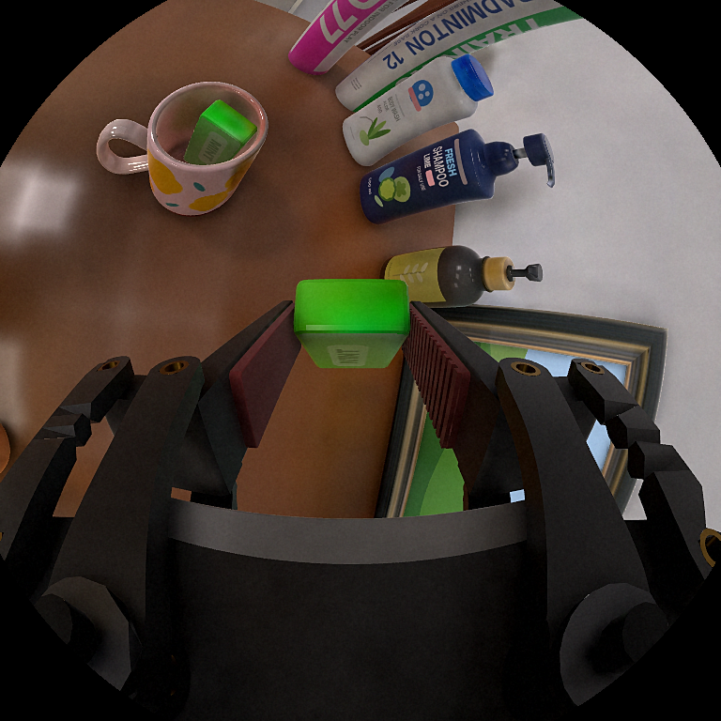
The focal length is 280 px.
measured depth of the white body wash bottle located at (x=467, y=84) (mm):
162
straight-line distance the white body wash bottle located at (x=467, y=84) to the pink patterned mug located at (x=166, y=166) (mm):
272
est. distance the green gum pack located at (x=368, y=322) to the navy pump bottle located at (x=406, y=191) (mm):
249
